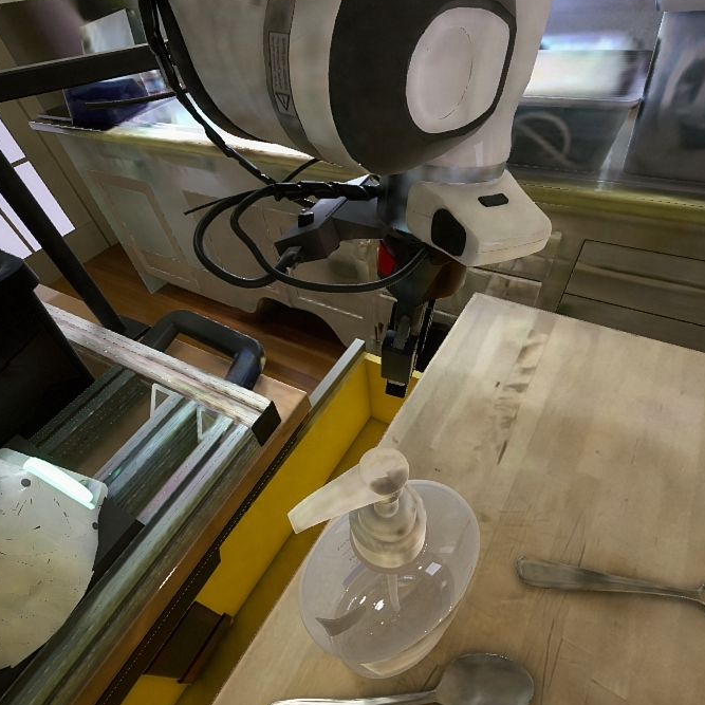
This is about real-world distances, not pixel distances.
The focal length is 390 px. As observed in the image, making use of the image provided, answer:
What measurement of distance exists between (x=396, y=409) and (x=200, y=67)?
20.84 inches

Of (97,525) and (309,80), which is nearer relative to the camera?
(309,80)

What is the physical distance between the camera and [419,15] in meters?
0.156

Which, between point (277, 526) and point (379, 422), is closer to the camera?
point (277, 526)

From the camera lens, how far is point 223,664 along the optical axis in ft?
1.579

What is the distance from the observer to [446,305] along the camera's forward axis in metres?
1.142

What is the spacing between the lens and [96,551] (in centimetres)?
32.5

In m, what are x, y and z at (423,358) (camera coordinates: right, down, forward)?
(0.209, 0.023, 1.175)

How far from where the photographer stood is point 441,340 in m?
1.106

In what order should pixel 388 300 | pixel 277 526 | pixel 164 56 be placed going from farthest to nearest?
pixel 388 300 → pixel 277 526 → pixel 164 56

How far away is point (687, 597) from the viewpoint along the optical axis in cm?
30.2

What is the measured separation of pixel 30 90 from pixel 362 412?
1.892 ft

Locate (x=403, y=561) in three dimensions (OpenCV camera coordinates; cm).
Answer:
(2.0, 8.2, 15.0)

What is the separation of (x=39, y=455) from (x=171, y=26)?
0.409 metres

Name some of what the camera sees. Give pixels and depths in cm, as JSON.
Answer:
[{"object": "silver spoon", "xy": [488, 702], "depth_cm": 27.0}, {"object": "silver fork", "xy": [539, 572], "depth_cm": 32.8}]

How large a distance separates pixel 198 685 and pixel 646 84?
110.1 centimetres

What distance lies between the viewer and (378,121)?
0.574 feet

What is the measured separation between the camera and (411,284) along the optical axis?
31.8cm
